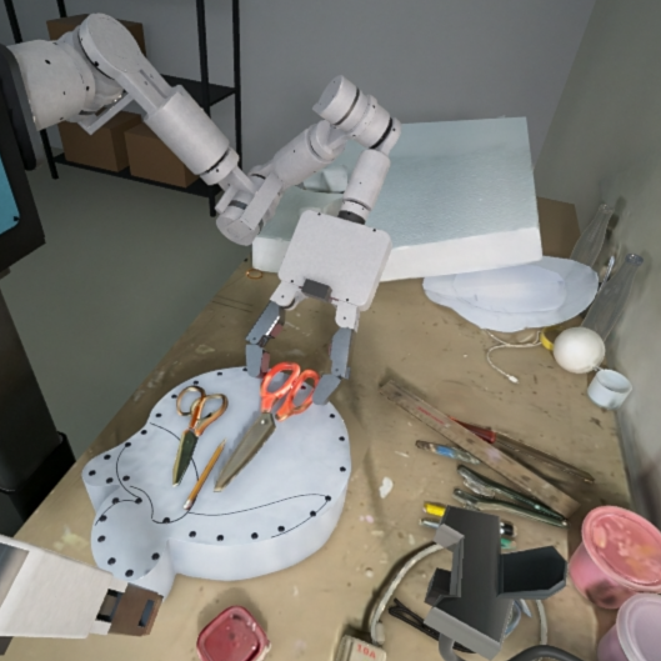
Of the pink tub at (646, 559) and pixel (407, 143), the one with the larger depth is pixel (407, 143).
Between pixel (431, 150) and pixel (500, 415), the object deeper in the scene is pixel (431, 150).
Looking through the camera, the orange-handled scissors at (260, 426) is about 0.74 m away.
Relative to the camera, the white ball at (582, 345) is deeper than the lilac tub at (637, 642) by 0.44 m.
